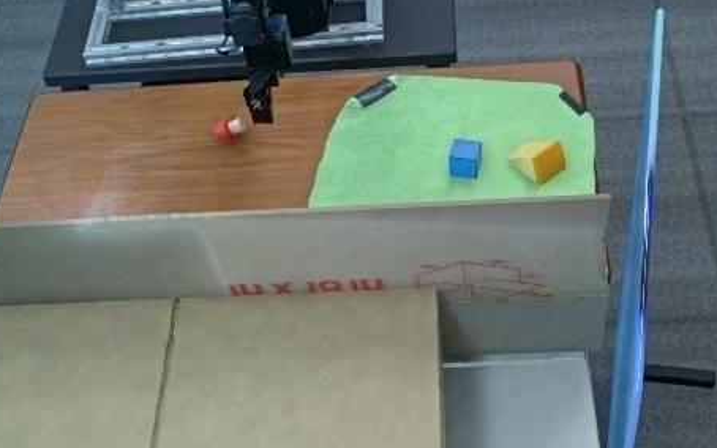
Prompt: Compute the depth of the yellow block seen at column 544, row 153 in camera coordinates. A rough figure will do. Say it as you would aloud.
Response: one hundred sixteen centimetres

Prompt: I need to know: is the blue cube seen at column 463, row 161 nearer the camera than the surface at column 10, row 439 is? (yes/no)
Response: no

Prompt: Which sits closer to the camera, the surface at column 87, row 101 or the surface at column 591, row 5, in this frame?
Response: the surface at column 87, row 101

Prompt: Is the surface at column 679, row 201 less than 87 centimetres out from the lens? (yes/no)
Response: no

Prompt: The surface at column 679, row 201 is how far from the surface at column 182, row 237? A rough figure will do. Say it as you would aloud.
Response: one hundred thirty-one centimetres

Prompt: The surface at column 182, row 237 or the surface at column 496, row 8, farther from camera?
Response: the surface at column 496, row 8

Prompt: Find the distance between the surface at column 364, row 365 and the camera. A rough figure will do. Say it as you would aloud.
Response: one hundred two centimetres

